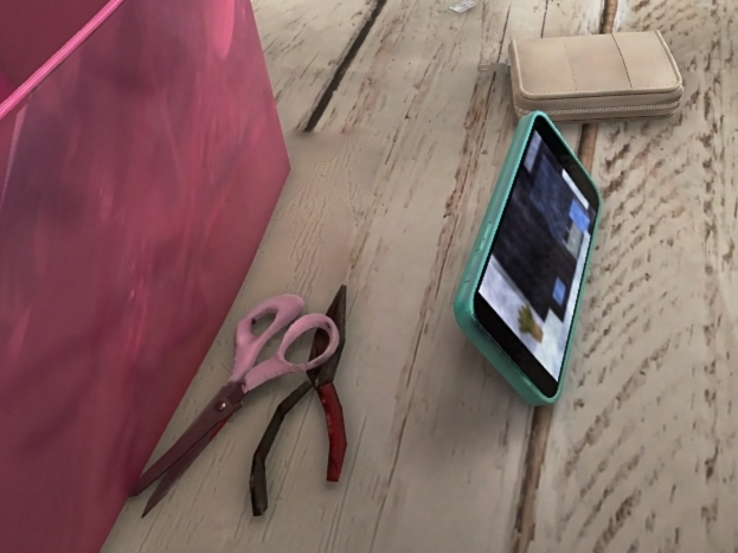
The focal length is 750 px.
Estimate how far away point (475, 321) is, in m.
0.332
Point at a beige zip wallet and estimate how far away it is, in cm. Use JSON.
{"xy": [582, 84], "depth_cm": 51.6}
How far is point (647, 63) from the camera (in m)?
0.525
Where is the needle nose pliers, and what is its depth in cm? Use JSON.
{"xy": [337, 454], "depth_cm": 35.6}
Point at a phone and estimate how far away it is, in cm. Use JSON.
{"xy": [546, 255], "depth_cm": 39.4}
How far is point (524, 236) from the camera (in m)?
0.382
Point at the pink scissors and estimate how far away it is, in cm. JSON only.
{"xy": [248, 347], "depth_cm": 40.7}
